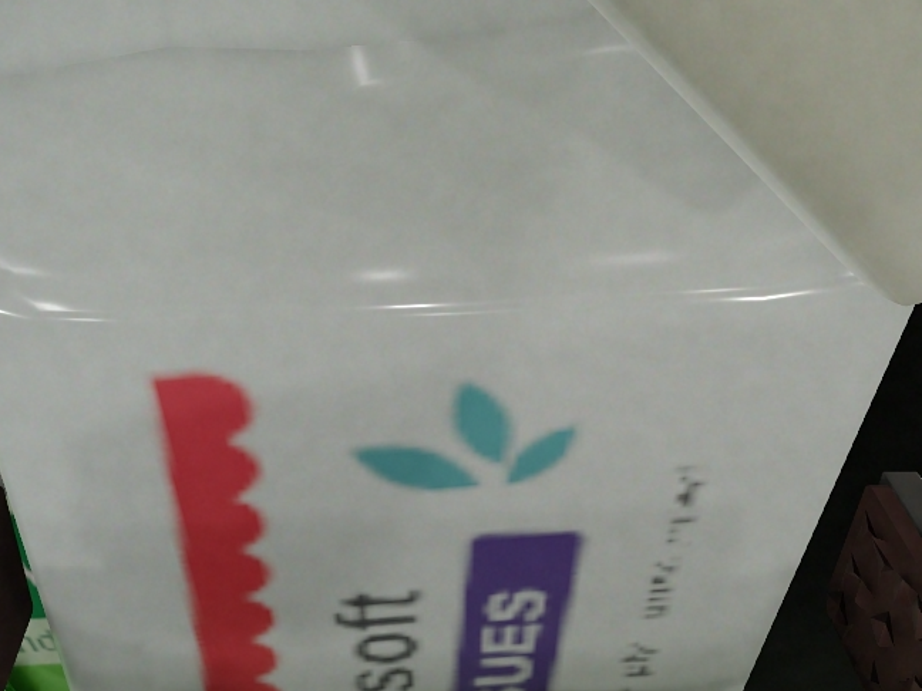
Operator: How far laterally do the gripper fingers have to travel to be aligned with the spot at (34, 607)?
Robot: left: 2.1 inches
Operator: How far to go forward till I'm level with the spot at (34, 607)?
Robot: about 0.7 inches
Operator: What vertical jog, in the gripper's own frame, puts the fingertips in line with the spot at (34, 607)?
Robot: down: 1.2 inches
